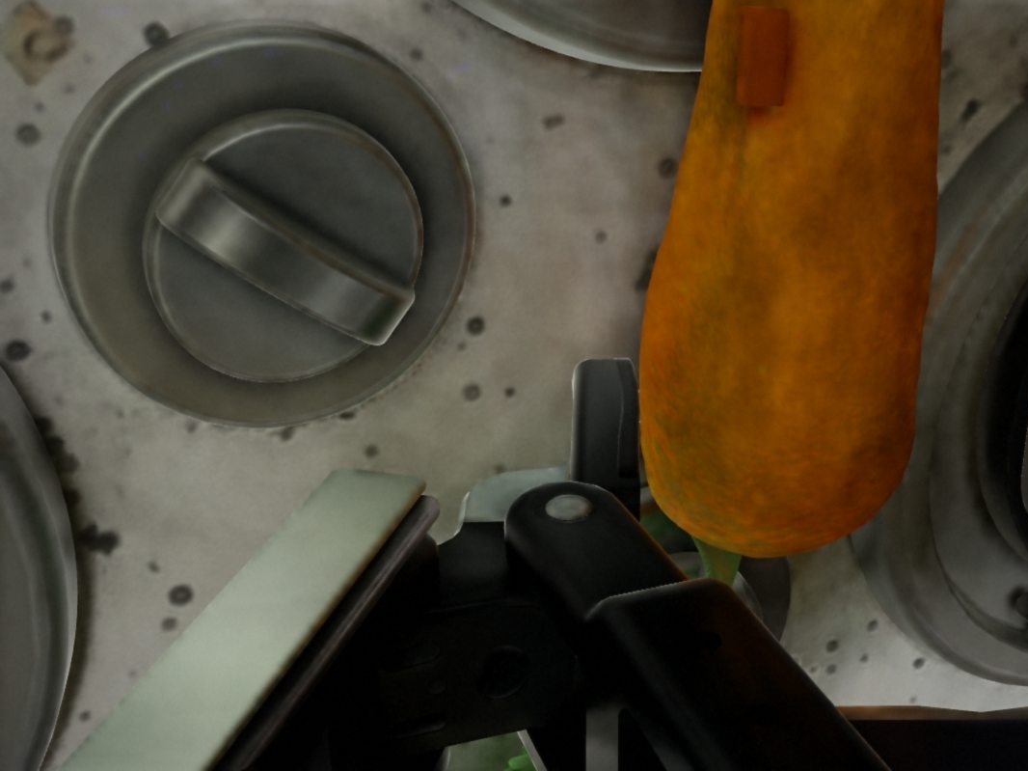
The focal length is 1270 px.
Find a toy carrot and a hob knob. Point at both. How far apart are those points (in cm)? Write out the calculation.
Toy carrot: pixel (785, 180), depth ≈ 14.8 cm
Hob knob: pixel (314, 247), depth ≈ 14.9 cm
Offset in the image plane ≈ 5.6 cm
Depth offset = 14.9 - 14.8 = 0.1 cm
Total distance = √(offset in the image plane² + depth offset²) = √(5.6² + 0.1²) = 5.6 cm
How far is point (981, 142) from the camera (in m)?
0.21
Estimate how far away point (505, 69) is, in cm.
17.1
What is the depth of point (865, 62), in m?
0.14
